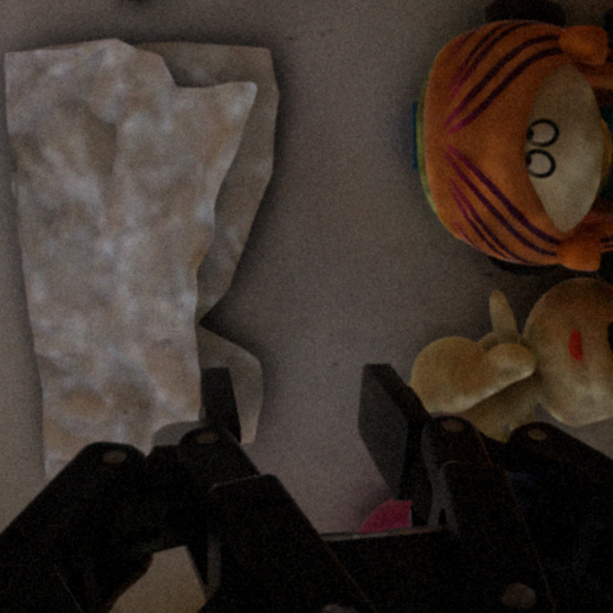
Given the spot at (x=196, y=561) and the cream toy rabbit @ (x=582, y=364), the farther one from the lens is the cream toy rabbit @ (x=582, y=364).
Given the spot at (x=480, y=503) and the spot at (x=287, y=123), the farther one from the lens is the spot at (x=287, y=123).
Given the spot at (x=30, y=601) and the spot at (x=524, y=355), the farther one from the lens is the spot at (x=524, y=355).
Given the spot at (x=308, y=408) and the spot at (x=101, y=515), the farther one from the lens is the spot at (x=308, y=408).
distance from the cream toy rabbit @ (x=582, y=364) to the spot at (x=196, y=561) is roughly 152 mm
The segment joining the spot at (x=524, y=355) and the spot at (x=480, y=503) has a length of 116 mm.
The spot at (x=30, y=601) and the spot at (x=308, y=408) are 197 mm apart.
